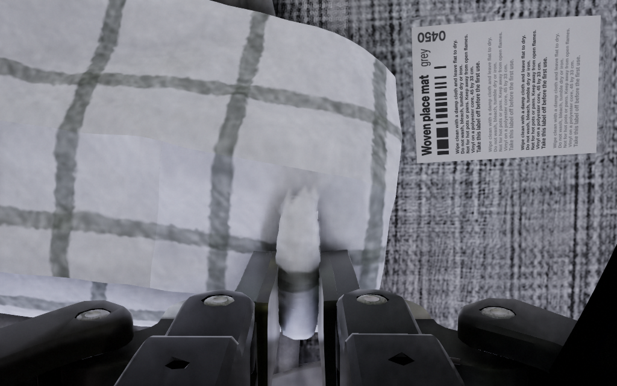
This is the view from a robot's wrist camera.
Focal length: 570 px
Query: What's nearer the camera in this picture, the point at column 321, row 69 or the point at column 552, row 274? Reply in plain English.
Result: When the point at column 321, row 69 and the point at column 552, row 274 are compared by distance to the camera, the closer is the point at column 321, row 69.
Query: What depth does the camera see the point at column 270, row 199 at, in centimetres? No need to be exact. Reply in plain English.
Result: From where the picture was taken, the point at column 270, row 199 is about 13 cm away.
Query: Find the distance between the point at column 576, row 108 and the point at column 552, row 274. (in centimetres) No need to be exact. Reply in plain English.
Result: The real-world distance between the point at column 576, row 108 and the point at column 552, row 274 is approximately 6 cm.
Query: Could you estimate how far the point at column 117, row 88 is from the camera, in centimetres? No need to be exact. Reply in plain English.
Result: The camera is separated from the point at column 117, row 88 by 15 cm.
